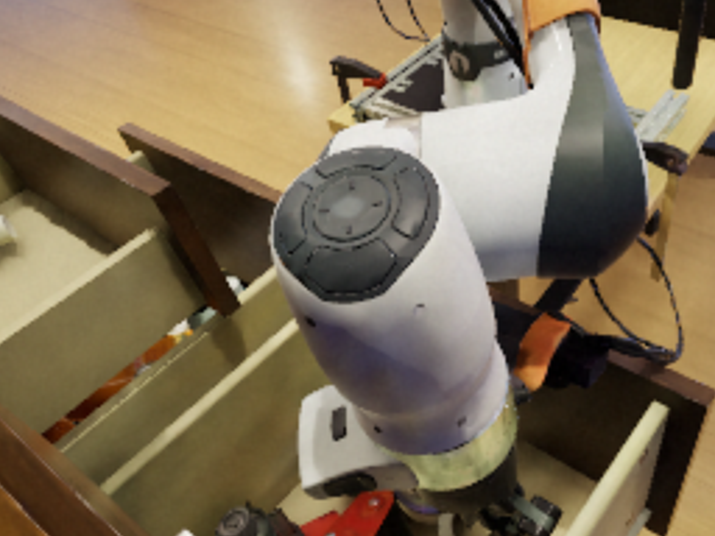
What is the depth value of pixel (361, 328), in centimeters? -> Roughly 24.1 centimetres from the viewpoint.
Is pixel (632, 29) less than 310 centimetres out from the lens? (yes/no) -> yes
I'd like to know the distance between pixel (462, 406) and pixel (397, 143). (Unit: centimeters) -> ~12.8 centimetres
